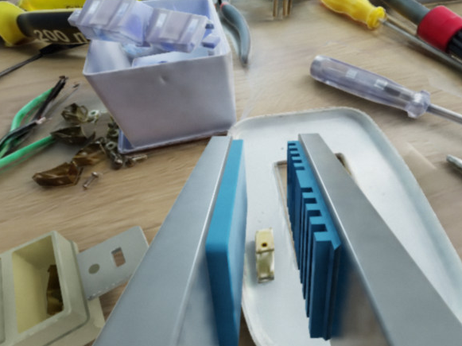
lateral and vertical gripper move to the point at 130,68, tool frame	Left: 2.3 inches; up: 0.9 inches
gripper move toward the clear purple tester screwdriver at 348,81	Right: 2.3 inches; up: 0.4 inches; forward: 4.7 inches
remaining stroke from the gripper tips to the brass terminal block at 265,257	0.6 inches
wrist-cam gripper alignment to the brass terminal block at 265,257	Left: 0.0 inches; down: 1.7 inches
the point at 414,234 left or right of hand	Right
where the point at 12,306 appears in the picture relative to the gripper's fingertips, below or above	Below
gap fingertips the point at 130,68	3.4 inches
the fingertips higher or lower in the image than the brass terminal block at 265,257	Higher
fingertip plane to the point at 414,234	1.1 inches
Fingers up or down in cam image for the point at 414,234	Down
